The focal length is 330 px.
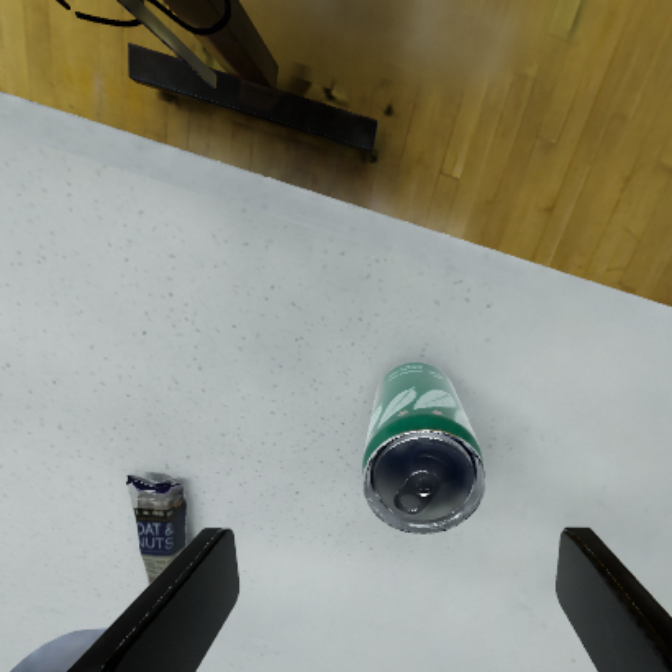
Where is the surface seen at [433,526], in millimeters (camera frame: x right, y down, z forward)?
(48, 91, 132)

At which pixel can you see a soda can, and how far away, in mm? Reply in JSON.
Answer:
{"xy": [446, 467], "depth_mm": 126}

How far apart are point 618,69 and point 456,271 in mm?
1126

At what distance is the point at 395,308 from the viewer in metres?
0.219

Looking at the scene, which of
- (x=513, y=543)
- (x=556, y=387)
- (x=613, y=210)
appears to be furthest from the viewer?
(x=613, y=210)

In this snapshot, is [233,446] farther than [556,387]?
Yes

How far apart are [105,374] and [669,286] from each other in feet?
4.495

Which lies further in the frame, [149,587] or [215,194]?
[215,194]

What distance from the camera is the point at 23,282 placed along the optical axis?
10.65 inches

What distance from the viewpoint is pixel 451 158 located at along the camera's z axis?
3.147ft

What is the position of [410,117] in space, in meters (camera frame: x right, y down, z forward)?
(0.240, -0.569, 0.970)

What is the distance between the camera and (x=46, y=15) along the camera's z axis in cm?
114.1

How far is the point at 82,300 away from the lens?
0.265m

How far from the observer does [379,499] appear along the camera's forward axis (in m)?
0.139

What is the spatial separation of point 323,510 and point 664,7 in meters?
1.383

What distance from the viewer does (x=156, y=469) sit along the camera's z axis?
0.927 ft

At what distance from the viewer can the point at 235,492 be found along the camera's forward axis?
0.273 m

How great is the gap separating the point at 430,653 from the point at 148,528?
11.45 inches
